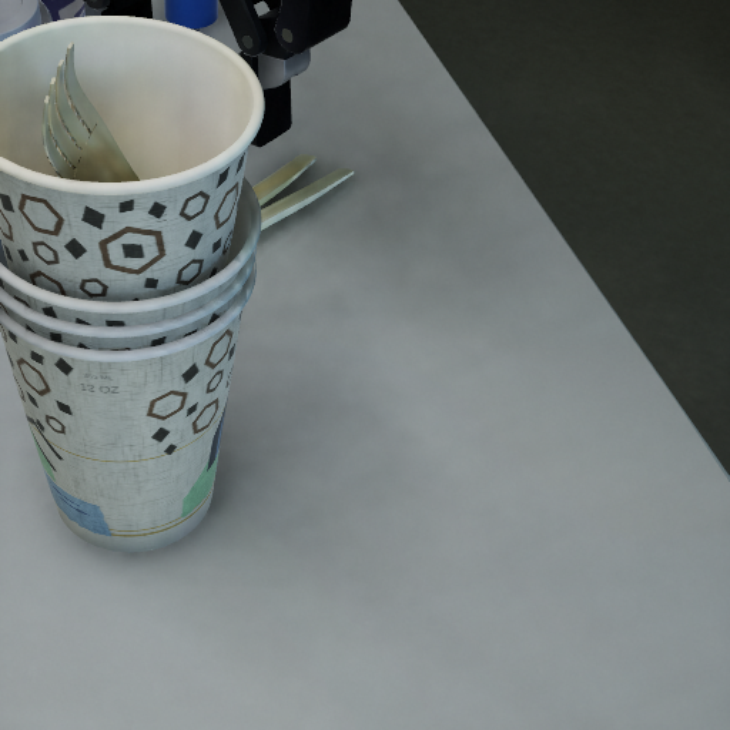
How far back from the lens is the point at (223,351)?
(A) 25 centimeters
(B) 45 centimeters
(B) 45 centimeters
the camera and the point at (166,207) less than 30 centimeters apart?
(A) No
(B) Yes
(A) No
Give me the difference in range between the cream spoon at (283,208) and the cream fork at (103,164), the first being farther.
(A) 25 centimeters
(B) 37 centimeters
(A) 25 centimeters
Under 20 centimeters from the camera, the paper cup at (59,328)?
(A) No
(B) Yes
(A) No
